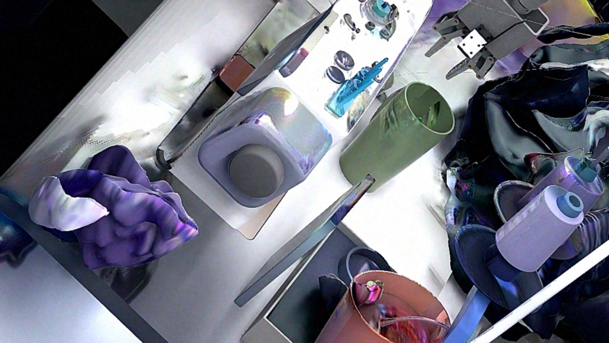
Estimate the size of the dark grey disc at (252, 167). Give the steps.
Real span: about 6.9 cm
Endpoints: (234, 154), (278, 187)
Apparent span = sqrt((278 - 234)^2 + (187 - 154)^2) = 55 px
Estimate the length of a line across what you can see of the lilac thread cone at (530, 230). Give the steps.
Real span: about 6.5 cm
Endpoints: (515, 215), (553, 252)
Apparent span = sqrt((553 - 515)^2 + (252 - 215)^2) = 53 px
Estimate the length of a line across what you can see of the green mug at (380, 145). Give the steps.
Real span: about 18.3 cm
Endpoints: (343, 175), (442, 96)
Apparent span = sqrt((442 - 343)^2 + (175 - 96)^2) = 127 px
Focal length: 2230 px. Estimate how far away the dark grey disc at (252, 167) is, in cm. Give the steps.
Distance = focal length * real span / apparent span = 2230 * 6.9 / 55 = 279.8 cm
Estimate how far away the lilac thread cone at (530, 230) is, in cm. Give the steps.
Distance = focal length * real span / apparent span = 2230 * 6.5 / 53 = 273.5 cm
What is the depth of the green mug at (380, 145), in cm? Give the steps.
Distance = focal length * real span / apparent span = 2230 * 18.3 / 127 = 321.3 cm
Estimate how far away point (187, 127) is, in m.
3.079
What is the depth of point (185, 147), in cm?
301.2
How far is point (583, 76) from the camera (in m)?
3.277
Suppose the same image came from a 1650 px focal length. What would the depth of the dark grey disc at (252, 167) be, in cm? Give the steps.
Distance = focal length * real span / apparent span = 1650 * 6.9 / 55 = 207.0 cm
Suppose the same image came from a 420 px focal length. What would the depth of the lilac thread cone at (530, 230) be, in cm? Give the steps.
Distance = focal length * real span / apparent span = 420 * 6.5 / 53 = 51.5 cm
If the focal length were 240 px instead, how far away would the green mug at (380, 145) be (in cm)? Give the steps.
Distance = focal length * real span / apparent span = 240 * 18.3 / 127 = 34.6 cm
